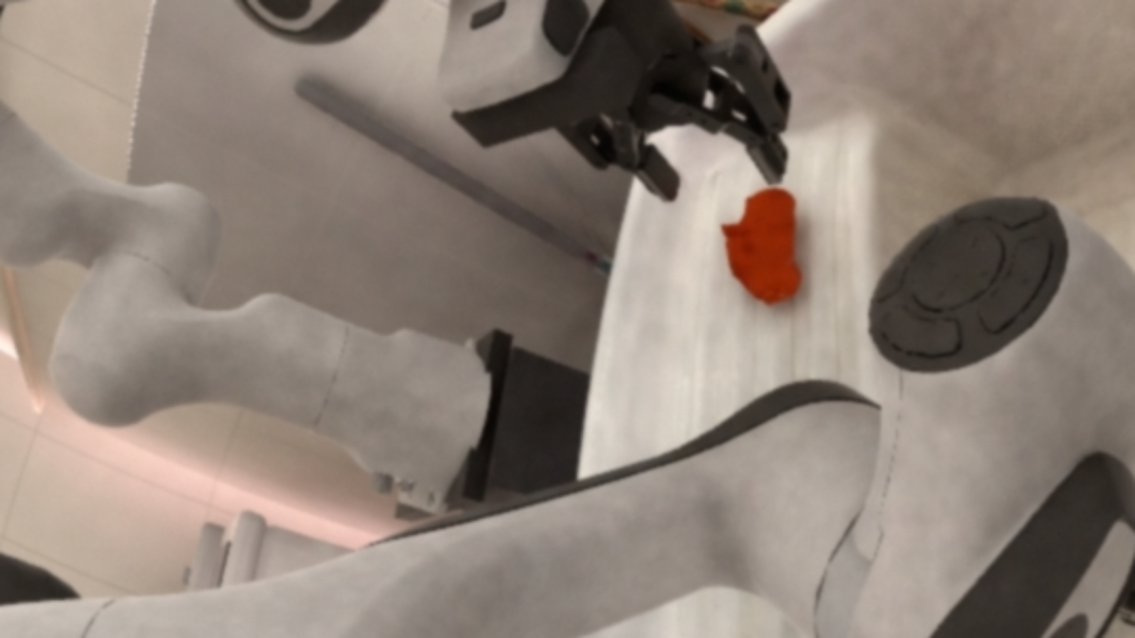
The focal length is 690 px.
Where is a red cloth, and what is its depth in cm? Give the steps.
Pixel: (766, 221)
Edge pixels: (725, 250), (792, 244)
Apparent size = √((792 − 725)² + (250 − 244)²) = 67 px
Physical size ≈ 4.9 cm
Distance = focal length × physical size / apparent size = 690 × 4.9 / 67 = 50.5 cm
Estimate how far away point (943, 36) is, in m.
0.444
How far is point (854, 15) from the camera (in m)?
0.451
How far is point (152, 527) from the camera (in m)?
1.474
